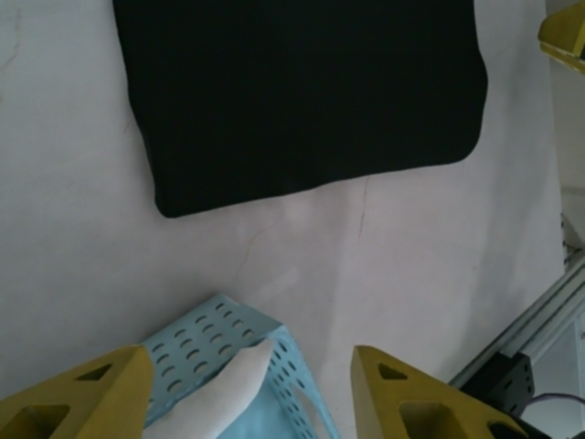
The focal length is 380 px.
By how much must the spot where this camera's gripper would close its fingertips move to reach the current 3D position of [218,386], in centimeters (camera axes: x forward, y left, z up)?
(7.3, 2.3, -4.3)

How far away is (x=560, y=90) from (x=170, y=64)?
507 millimetres

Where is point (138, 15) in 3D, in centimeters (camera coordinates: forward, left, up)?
(21.0, 8.5, 11.2)

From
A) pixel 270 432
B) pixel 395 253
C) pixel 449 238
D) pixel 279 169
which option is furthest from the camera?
pixel 449 238

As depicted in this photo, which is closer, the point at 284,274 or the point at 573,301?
the point at 284,274

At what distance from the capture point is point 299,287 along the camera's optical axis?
12.16 inches

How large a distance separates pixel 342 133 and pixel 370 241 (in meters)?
0.110

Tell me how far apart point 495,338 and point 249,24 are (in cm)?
46.0

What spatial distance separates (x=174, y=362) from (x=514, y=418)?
0.380m

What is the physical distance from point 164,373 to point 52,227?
104 millimetres

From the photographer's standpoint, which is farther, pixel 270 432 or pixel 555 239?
pixel 555 239

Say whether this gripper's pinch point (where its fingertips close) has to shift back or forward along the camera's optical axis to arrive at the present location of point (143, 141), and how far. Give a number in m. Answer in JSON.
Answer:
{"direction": "forward", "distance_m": 0.122}

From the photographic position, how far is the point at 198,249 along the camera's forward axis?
262 millimetres

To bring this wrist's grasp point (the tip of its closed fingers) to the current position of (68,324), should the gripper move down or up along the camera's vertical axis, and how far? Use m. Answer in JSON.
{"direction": "down", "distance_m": 0.028}

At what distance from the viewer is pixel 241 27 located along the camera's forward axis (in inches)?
9.15

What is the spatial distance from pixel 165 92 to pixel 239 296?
14.9 centimetres

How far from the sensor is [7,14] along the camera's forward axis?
0.192 m

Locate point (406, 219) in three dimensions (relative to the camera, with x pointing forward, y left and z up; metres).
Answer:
(0.359, -0.107, 0.000)

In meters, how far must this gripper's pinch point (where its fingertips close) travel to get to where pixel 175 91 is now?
0.168

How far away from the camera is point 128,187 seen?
0.765ft

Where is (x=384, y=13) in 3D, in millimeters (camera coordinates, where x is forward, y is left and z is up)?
(280, -68, 151)

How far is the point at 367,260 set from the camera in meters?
0.342

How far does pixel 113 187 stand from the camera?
0.229m

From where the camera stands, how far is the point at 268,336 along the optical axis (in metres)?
0.197

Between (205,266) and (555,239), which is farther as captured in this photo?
(555,239)

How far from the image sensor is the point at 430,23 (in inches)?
11.79

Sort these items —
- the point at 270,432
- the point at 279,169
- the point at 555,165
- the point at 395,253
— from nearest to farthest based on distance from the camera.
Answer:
1. the point at 279,169
2. the point at 270,432
3. the point at 395,253
4. the point at 555,165
